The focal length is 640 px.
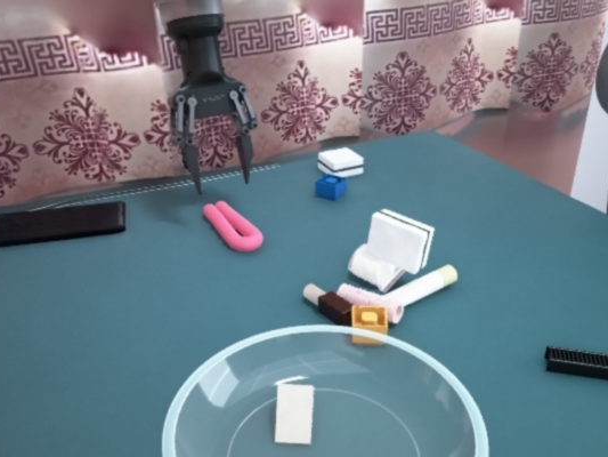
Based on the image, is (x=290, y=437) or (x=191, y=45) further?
(x=191, y=45)

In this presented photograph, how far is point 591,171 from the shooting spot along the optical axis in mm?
2085

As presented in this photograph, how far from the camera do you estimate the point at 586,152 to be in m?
2.034

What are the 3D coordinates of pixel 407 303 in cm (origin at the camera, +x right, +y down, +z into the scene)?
(10.4, 7.5, 64.4)

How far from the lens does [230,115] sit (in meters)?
0.789

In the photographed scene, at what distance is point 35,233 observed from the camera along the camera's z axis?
2.539ft

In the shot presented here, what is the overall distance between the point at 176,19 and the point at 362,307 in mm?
379

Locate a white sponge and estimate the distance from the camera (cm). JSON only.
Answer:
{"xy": [398, 232], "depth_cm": 64.0}

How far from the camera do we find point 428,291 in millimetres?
657

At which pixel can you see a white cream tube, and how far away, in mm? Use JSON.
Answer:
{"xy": [431, 283], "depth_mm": 659}

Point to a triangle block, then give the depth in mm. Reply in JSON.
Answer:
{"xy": [297, 417], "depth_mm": 493}

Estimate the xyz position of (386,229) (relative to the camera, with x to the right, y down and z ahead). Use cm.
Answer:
(8.3, 0.1, 64.8)

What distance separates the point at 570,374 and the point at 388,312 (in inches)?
6.57

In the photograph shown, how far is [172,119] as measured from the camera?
757 mm

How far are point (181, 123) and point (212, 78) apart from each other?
65 mm

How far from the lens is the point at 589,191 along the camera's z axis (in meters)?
2.123

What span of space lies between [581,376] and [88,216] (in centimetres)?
59.3

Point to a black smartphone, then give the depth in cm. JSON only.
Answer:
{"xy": [15, 226], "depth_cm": 79.0}

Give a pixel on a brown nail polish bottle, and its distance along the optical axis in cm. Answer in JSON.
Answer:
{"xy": [338, 312], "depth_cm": 61.3}

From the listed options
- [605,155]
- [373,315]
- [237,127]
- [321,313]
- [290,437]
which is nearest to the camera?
[290,437]

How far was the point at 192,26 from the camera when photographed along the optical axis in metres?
0.711

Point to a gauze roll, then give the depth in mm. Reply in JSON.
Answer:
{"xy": [373, 271], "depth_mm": 666}

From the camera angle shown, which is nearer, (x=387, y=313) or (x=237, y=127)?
(x=387, y=313)
